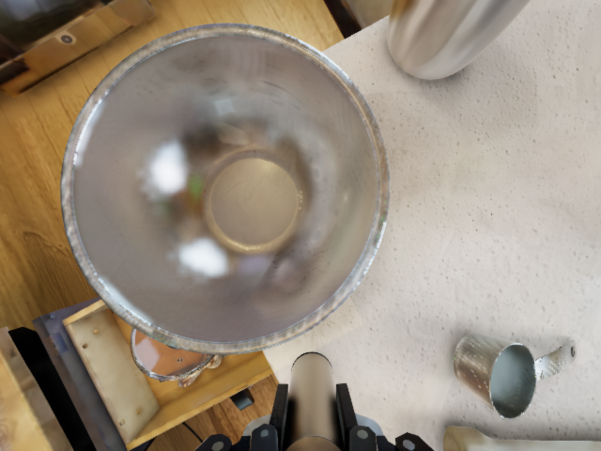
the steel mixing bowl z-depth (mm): 221
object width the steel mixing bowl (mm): 198
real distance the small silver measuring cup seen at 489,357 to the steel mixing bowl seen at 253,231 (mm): 207
